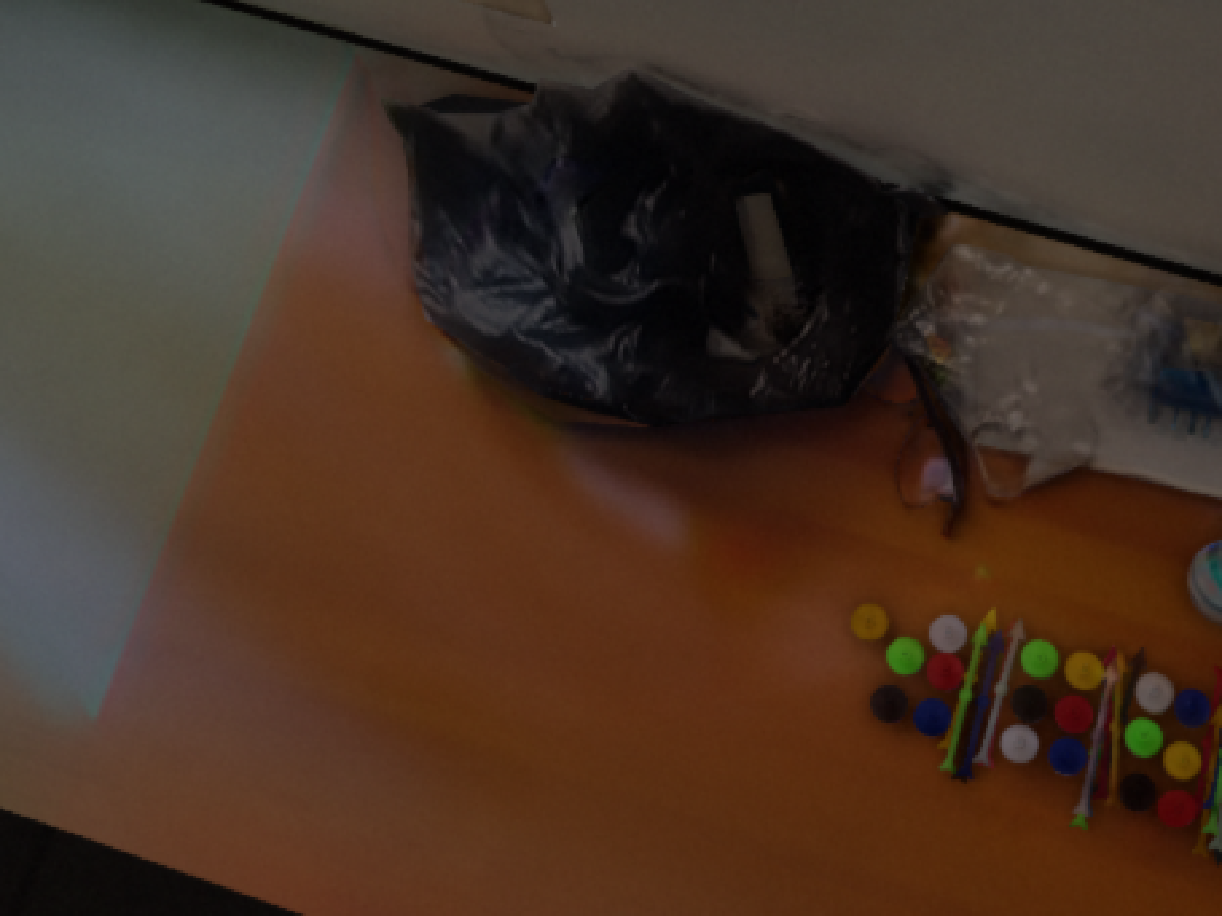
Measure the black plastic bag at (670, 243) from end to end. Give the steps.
Actual span ≈ 37.1 cm
Endpoints: (411, 273), (947, 213)
Apparent span = sqrt((947 - 411)^2 + (273 - 213)^2) = 539 px
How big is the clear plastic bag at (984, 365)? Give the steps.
Actual span ≈ 15.4 cm
Endpoints: (899, 318), (1098, 429)
Apparent span = sqrt((1098 - 899)^2 + (429 - 318)^2) = 228 px
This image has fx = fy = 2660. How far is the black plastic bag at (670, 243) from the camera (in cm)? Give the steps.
Depth = focal length * actual span / apparent span = 2660 * 37.1 / 539 = 183.1 cm
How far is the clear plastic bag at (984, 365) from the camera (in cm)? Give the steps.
Depth = focal length * actual span / apparent span = 2660 * 15.4 / 228 = 179.7 cm
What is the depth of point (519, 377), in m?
1.787
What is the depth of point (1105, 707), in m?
1.714
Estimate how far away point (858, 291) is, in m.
1.755
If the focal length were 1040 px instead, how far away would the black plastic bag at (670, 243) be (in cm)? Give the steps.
Depth = focal length * actual span / apparent span = 1040 * 37.1 / 539 = 71.6 cm
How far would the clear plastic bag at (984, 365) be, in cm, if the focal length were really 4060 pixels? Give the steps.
Depth = focal length * actual span / apparent span = 4060 * 15.4 / 228 = 274.2 cm
